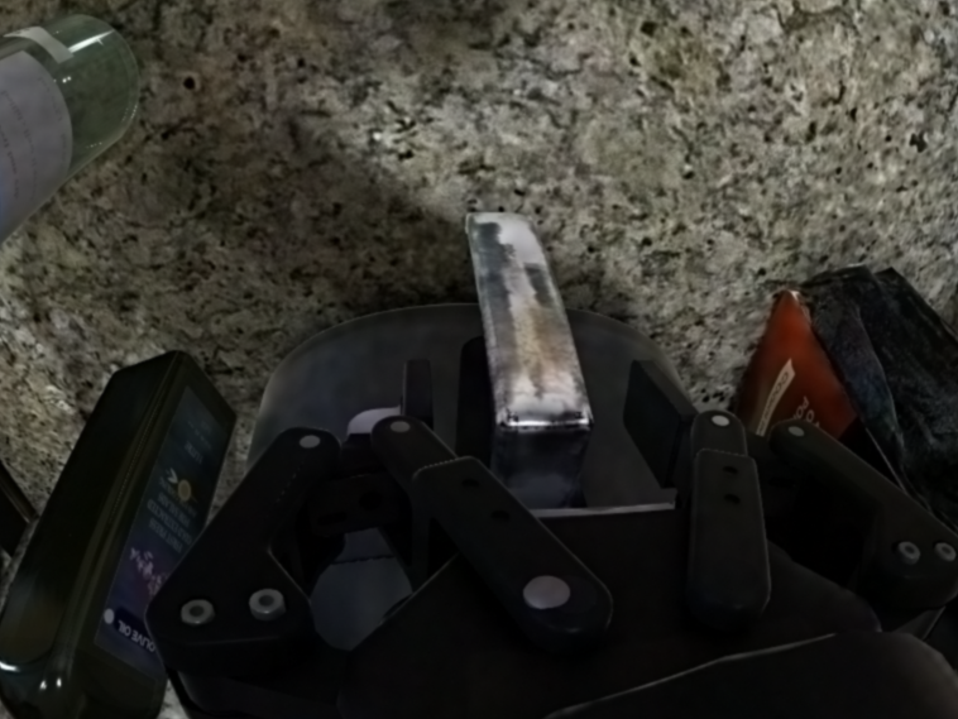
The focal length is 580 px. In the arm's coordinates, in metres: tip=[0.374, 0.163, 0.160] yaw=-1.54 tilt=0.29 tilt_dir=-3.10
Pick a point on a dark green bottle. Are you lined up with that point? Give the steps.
Dark green bottle: at (119, 509)
Where the gripper would land: (492, 215)
Offset right in the image ≈ -0.178 m
Offset up in the image ≈ -0.109 m
Image right, in the arm's axes = (cos(yaw), sin(yaw)) = (cos(-1.54), sin(-1.54)) = (0.031, -1.000)
Image up, in the arm's axes = (-sin(yaw), cos(yaw)) = (1.000, 0.031)
Move = offset right × image right + offset up × image up = -0.178 × (0.031, -1.000) + (-0.109) × (1.000, 0.031) = (-0.115, 0.175) m
New position = tip + move = (0.374, 0.163) + (-0.115, 0.175) = (0.259, 0.338) m
Length of the move = √((-0.115)² + 0.175²) = 0.209 m
Lined up (within 0.02 m)? 0.209 ≥ 0.02, so no
